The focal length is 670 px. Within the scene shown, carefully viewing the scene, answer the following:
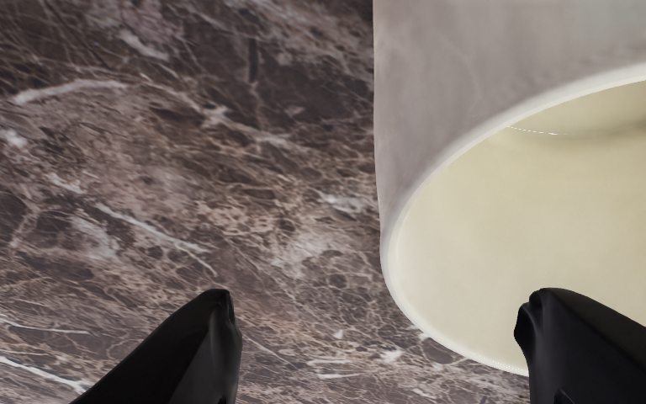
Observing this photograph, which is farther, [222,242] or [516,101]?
[222,242]

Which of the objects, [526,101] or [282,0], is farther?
[282,0]

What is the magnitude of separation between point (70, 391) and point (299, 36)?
331 mm

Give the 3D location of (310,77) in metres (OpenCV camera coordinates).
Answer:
(-0.004, -0.037, 0.197)

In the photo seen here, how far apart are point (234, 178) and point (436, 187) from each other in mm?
97

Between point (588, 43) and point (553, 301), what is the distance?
1.28 inches

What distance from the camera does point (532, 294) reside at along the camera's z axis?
0.271 ft

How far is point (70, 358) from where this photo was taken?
38.4cm

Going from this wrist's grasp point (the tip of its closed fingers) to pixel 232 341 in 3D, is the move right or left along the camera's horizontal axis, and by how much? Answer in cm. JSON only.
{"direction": "left", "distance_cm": 1.9}

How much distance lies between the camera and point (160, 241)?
276mm

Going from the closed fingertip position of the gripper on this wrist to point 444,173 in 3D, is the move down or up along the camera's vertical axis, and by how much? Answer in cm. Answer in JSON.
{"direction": "up", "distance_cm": 2.3}

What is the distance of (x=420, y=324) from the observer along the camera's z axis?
131 mm

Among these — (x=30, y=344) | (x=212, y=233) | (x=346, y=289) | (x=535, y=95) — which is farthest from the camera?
(x=30, y=344)

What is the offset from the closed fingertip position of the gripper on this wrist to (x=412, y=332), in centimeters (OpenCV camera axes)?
(3.3, 4.4, 22.4)

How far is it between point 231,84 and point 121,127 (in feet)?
0.152

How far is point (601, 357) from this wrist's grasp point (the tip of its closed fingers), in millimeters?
30

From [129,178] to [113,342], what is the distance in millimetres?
148

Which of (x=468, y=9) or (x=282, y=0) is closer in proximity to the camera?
(x=468, y=9)

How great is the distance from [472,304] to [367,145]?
8.3 centimetres

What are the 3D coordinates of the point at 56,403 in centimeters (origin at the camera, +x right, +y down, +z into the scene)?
(-17.8, 13.4, 44.7)

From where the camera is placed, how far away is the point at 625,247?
16.3cm

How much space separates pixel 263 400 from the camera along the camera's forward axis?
39.9cm

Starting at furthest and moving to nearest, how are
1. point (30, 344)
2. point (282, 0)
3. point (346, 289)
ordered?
point (30, 344) > point (346, 289) > point (282, 0)

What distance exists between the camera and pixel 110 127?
22.4 cm

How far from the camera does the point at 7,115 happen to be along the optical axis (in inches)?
8.90

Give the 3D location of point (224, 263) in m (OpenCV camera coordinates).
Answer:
(-0.042, 0.026, 0.284)

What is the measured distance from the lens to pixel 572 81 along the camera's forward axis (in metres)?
0.081
